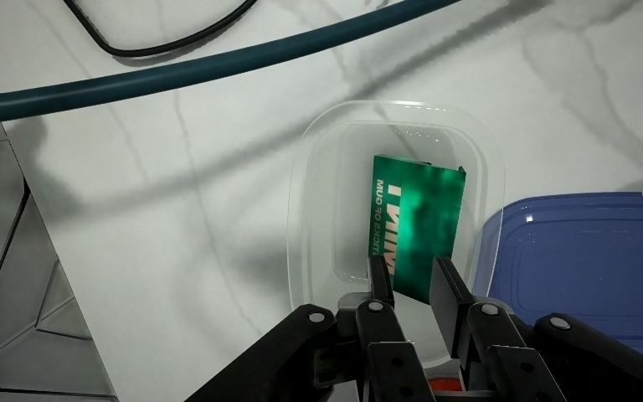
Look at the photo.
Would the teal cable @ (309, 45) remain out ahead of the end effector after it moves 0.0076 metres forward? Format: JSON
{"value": true}
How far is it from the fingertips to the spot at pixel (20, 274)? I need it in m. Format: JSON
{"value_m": 0.322}
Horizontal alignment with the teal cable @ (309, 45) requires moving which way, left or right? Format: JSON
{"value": "left"}
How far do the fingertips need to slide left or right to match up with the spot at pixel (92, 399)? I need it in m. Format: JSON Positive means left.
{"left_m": 0.255}
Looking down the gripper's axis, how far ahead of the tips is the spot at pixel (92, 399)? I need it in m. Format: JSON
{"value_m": 0.136}
